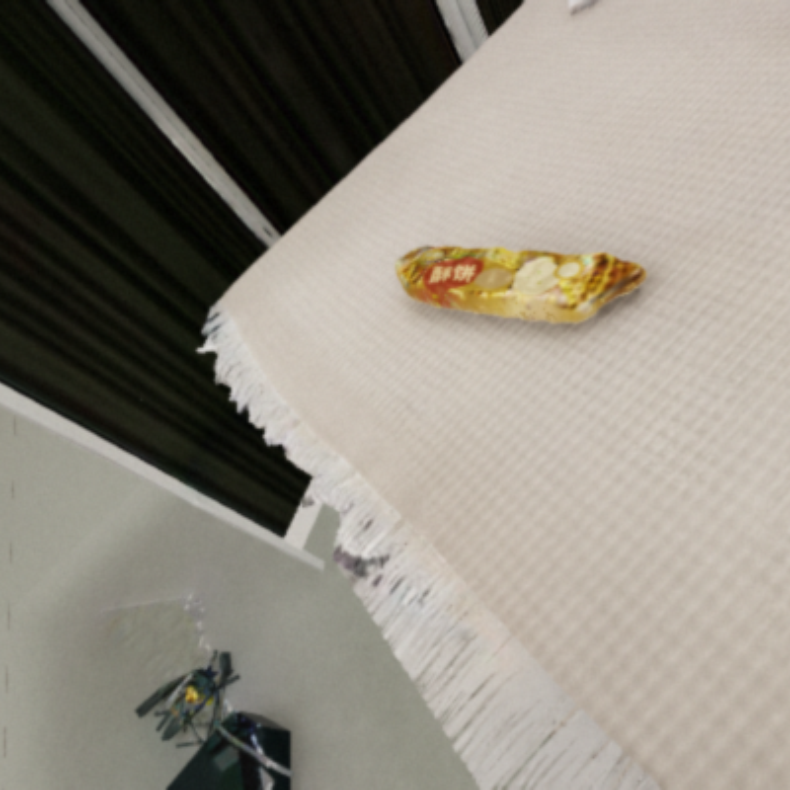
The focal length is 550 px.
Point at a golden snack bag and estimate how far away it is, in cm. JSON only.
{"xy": [555, 283], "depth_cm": 36.8}
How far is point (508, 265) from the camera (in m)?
0.40
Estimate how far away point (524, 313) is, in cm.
39.4
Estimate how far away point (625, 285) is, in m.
0.36
